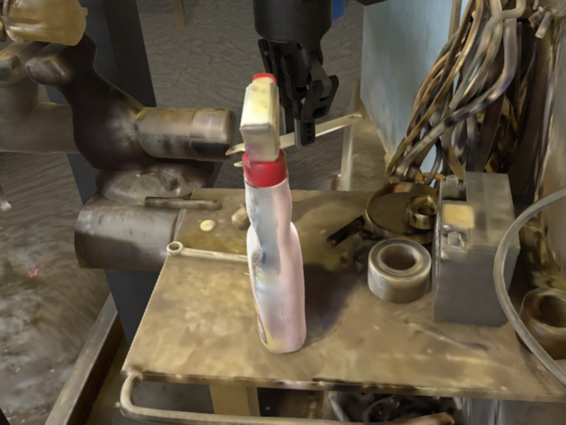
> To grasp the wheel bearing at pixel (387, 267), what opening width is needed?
The wheel bearing at pixel (387, 267) is roughly 6.2 cm across.
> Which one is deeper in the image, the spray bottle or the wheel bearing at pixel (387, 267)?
Between the wheel bearing at pixel (387, 267) and the spray bottle, the more distant from the lens is the wheel bearing.
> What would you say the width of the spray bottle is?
A gripper closing on the spray bottle needs an opening of about 3.5 cm.
